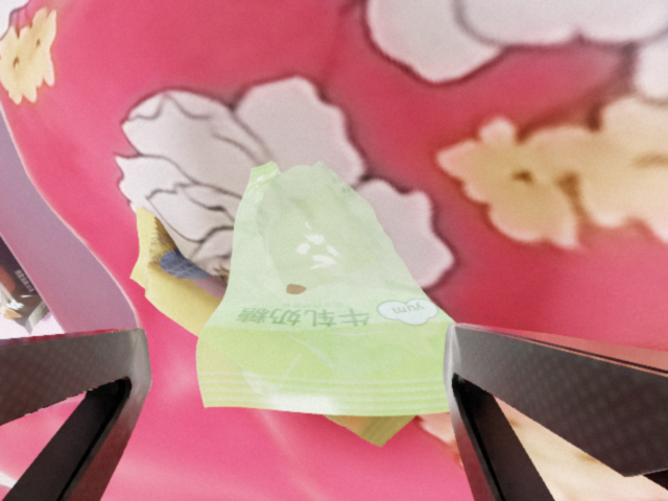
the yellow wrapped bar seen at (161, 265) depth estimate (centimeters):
11.6
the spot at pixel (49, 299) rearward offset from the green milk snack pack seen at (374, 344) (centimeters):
4.6
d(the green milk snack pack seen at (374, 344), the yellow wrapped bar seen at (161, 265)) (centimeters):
7.3
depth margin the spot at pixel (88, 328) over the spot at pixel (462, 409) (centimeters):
9.0
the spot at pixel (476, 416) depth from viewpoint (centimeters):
6.3
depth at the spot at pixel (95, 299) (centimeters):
16.0
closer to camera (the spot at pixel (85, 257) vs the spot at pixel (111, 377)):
spot at pixel (111, 377)
